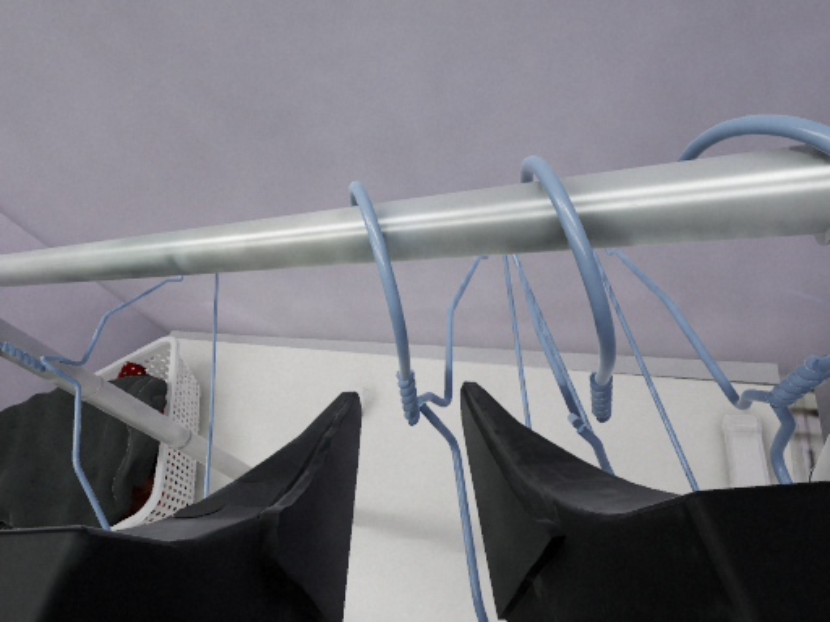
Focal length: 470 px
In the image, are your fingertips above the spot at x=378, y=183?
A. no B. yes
A. no
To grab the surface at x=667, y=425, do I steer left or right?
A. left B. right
B. right
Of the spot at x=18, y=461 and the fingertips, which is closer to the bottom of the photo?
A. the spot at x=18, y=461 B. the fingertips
A. the spot at x=18, y=461
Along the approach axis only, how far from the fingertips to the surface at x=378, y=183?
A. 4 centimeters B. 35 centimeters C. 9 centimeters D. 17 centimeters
B. 35 centimeters
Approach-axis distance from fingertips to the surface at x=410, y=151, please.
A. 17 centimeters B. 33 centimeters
B. 33 centimeters
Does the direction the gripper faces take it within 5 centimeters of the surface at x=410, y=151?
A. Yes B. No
B. No
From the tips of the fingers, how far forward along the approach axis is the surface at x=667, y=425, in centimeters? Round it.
4 centimeters
